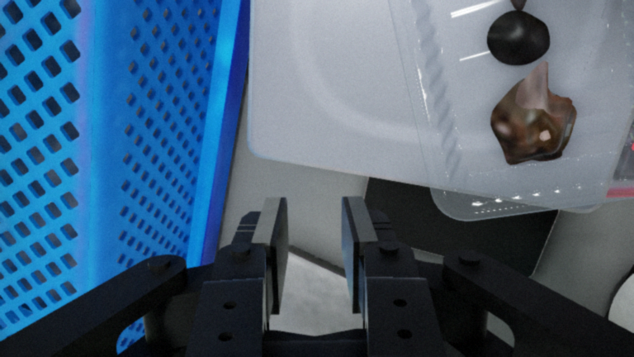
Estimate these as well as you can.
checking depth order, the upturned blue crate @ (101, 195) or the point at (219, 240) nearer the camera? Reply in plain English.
Depth-wise, of the upturned blue crate @ (101, 195) and the point at (219, 240), the nearer is the upturned blue crate @ (101, 195).

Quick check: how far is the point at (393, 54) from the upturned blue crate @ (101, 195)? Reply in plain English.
The 3D distance between the point at (393, 54) and the upturned blue crate @ (101, 195) comes to 20.5 cm.

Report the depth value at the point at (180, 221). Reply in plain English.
The point at (180, 221) lies at roughly 42.5 cm from the camera.

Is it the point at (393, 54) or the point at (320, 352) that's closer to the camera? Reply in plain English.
For the point at (393, 54) versus the point at (320, 352), closer to the camera is the point at (320, 352).

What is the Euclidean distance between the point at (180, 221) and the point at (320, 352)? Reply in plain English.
A straight line from the point at (180, 221) to the point at (320, 352) would be 36.4 cm long.

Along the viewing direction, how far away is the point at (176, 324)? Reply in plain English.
The z-distance from the camera to the point at (176, 324) is 11.0 cm.

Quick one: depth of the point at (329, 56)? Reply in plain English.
In this image, the depth of the point at (329, 56) is roughly 28.3 cm.

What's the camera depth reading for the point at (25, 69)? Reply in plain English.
The distance from the camera to the point at (25, 69) is 27.3 cm.

